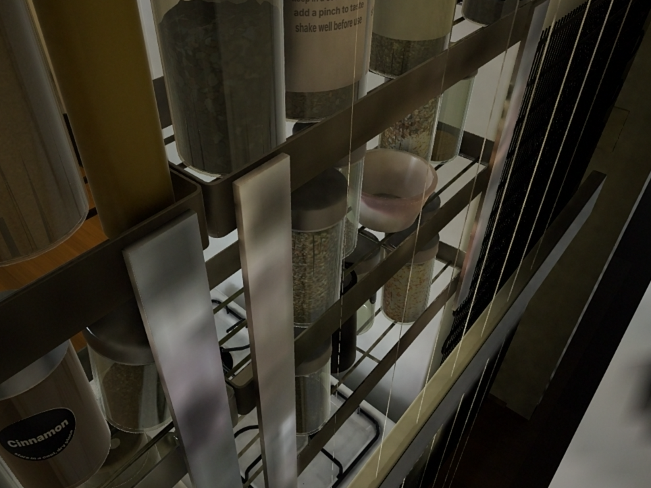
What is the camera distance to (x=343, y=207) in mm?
271

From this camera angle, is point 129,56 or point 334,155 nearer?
point 129,56

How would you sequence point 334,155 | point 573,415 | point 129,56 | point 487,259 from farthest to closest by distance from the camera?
1. point 573,415
2. point 487,259
3. point 334,155
4. point 129,56

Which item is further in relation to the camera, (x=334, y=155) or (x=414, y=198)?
(x=414, y=198)

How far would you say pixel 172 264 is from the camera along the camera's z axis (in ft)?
0.589

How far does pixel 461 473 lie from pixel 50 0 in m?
1.957

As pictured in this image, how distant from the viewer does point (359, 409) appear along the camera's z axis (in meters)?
0.949

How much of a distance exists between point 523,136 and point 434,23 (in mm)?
463

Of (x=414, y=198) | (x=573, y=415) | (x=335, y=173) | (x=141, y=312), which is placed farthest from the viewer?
(x=573, y=415)

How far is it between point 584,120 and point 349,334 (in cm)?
73.0

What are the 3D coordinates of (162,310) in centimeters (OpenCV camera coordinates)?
(-5.6, 2.3, 18.6)

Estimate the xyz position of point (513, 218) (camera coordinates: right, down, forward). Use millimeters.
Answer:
(303, -41, 873)

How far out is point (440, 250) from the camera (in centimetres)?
55.6

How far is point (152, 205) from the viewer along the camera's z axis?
17.6 centimetres

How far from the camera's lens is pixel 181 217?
0.176 metres

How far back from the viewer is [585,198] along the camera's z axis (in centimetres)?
97.8

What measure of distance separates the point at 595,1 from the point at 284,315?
62.6 centimetres

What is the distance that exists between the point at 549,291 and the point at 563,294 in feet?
0.139

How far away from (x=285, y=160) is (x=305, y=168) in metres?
0.023

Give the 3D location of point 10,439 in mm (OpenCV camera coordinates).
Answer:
(-121, 75, 208)

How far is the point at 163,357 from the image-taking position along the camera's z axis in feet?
0.649

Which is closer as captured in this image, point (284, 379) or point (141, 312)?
point (141, 312)

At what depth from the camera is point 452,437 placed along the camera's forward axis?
1.659m
